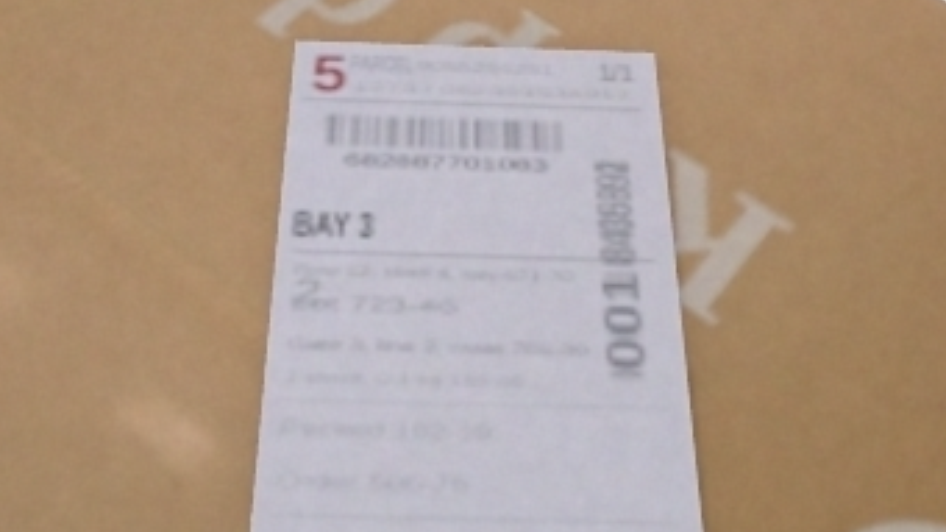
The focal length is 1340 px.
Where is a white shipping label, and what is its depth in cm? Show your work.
Position in the image: (566, 494)
Endpoints: (267, 342), (684, 349)
Span in pixels = sqrt((684 - 267)^2 + (349 - 342)^2) = 417 px
True span ≈ 7.6 cm
Depth = focal length * true span / span in pixels = 1340 * 7.6 / 417 = 24.4 cm
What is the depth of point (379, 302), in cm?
24.9
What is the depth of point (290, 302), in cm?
24.8
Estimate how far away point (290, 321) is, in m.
0.25
